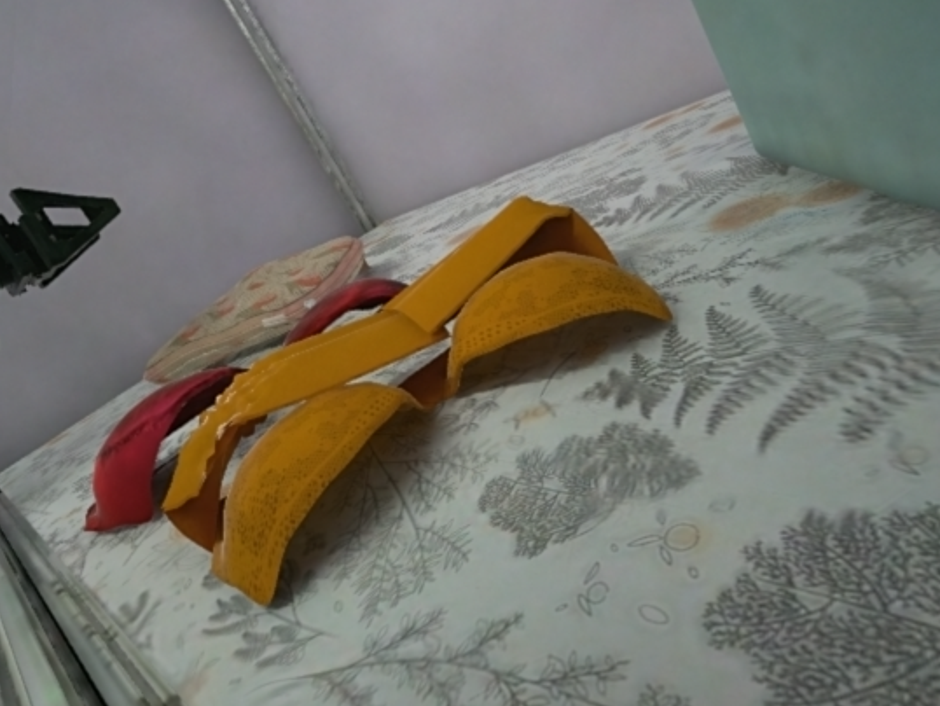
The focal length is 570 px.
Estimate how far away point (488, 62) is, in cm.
80.1
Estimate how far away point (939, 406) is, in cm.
14.5
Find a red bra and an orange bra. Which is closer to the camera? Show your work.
Red bra: pixel (121, 497), depth ~ 32.6 cm
Orange bra: pixel (252, 530), depth ~ 20.5 cm
Depths: 20.5 < 32.6
Closer: orange bra
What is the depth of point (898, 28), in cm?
18.5
